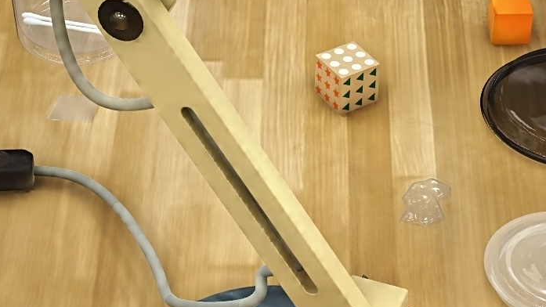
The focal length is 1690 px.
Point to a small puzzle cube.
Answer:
(337, 81)

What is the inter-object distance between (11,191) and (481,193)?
281mm

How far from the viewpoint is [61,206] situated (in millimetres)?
998

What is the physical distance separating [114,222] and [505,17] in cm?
30.7

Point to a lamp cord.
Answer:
(180, 306)

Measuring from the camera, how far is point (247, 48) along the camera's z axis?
3.690ft

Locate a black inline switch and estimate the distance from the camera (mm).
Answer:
[7,177], 997 mm

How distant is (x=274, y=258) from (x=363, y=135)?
0.27 metres

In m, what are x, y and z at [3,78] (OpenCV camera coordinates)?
(-0.175, -0.048, 1.096)

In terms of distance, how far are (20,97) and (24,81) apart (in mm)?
18

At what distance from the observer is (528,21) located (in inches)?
44.00

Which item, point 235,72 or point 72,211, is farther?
point 235,72

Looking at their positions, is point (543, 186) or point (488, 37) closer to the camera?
point (543, 186)

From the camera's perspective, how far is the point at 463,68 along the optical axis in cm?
110.9

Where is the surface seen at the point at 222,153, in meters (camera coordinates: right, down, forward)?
(-0.023, 0.000, 0.770)

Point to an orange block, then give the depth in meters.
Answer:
(510, 11), 1.115 meters

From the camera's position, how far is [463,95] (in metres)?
1.09

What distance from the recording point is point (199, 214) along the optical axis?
99.3cm

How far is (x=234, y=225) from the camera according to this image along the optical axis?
0.99m

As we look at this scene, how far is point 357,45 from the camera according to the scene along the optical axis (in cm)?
107.7
